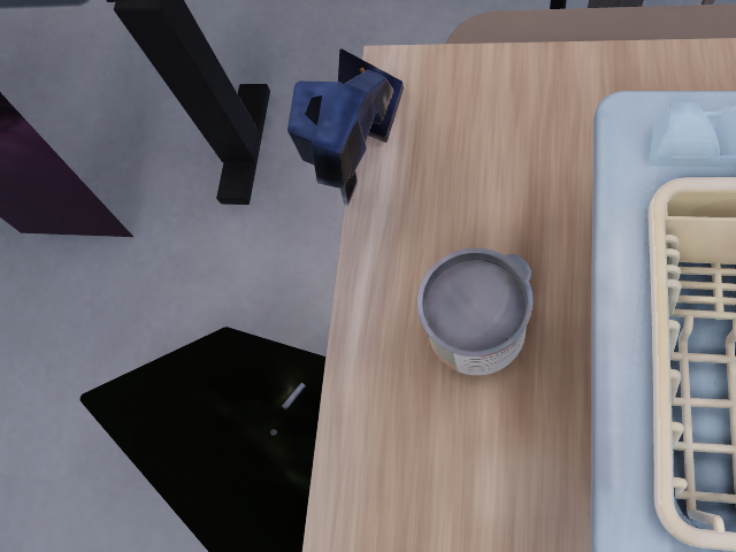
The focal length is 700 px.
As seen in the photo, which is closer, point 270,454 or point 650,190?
point 650,190

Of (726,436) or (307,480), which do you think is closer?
(726,436)

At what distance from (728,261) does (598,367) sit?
0.108 metres

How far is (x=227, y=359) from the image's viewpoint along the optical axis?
1012mm

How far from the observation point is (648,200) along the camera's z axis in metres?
0.379

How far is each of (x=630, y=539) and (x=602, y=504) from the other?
0.019 meters

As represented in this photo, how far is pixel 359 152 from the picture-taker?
46.6 cm

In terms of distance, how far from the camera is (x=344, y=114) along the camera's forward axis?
0.443 metres

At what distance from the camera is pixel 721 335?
1.312 ft

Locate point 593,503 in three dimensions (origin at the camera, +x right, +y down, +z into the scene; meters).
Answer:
(0.108, 0.108, 0.332)

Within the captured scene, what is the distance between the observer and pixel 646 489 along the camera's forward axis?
32.9cm

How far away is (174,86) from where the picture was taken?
112.6cm

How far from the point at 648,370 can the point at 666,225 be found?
8.0 cm

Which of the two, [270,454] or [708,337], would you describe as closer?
[708,337]

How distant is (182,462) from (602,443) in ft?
2.467

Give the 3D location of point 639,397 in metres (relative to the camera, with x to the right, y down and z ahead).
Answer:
(0.134, 0.060, 0.344)

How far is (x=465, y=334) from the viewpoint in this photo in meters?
0.406
